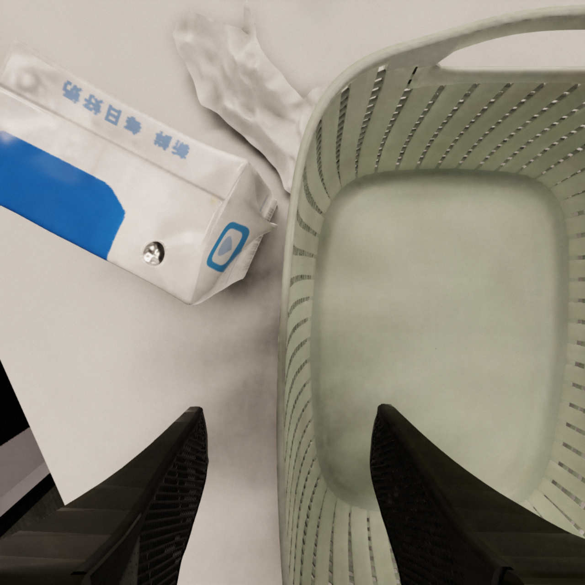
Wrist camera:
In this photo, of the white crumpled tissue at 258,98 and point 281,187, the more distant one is point 281,187.
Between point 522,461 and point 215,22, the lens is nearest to point 215,22.
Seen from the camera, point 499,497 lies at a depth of 2.9 inches.
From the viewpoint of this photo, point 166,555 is 3.3 inches away.
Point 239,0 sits 7.4 inches from the camera.
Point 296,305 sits 6.6 inches from the camera.
